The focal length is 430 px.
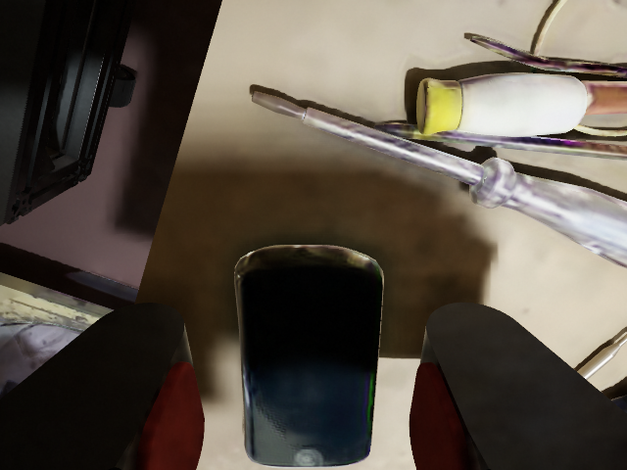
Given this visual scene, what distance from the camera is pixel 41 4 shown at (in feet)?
1.147

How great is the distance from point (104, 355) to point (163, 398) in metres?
0.020

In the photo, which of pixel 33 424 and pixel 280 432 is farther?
pixel 280 432

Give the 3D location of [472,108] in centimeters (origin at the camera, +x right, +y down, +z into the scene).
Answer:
(3.7, -3.0, 10.1)

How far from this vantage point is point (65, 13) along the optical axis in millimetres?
383

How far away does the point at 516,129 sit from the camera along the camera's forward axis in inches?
4.08

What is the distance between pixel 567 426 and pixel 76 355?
10.8 cm

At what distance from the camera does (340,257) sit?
12.3 cm

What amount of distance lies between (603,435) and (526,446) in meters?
0.016

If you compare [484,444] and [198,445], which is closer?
[484,444]

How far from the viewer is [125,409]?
0.090 metres

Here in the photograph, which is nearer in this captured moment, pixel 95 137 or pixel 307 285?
pixel 307 285

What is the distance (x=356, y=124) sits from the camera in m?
0.110

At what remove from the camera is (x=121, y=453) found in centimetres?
8.1

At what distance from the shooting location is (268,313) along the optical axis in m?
0.129

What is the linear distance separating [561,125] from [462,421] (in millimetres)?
72

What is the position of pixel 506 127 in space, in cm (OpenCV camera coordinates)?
(4.6, -2.6, 10.3)

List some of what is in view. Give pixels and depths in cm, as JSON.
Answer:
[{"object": "yellow white handled screwdriver", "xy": [569, 98], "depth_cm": 10.0}, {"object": "small black smartphone", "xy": [301, 358], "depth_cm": 13.6}, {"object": "thin cream strand", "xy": [534, 52], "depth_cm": 10.8}]
